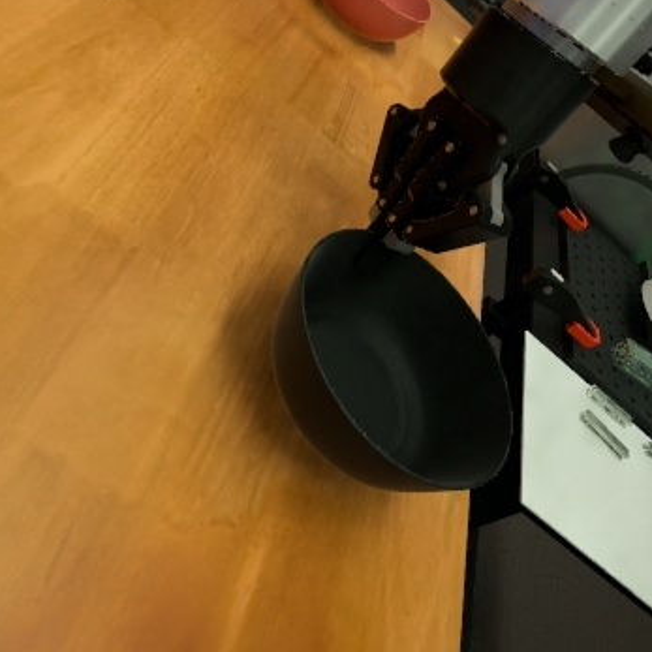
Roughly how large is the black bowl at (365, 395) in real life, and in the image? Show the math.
Physical size ≈ 16.3 cm
Edge pixels: (294, 278), (493, 477)
Size in pixels = √((493 - 294)² + (477 - 278)²) = 281 px
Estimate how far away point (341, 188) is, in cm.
61.9
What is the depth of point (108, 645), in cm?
29.9
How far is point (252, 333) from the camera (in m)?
0.454
